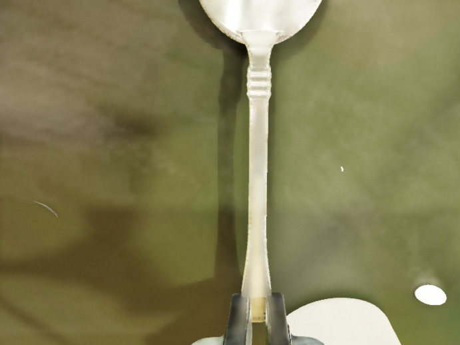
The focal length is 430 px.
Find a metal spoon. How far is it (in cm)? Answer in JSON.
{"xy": [252, 16], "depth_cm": 11.1}
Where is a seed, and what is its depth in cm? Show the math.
Pixel: (427, 297)
Edges: (415, 295), (445, 295)
Apparent size = 445 - 415 = 30 px
Real size ~ 1.5 cm
Depth = focal length * real size / apparent size = 430 * 1.5 / 30 = 21.5 cm
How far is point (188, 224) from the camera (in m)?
0.164
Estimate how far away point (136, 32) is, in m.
0.118
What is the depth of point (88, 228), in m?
0.160
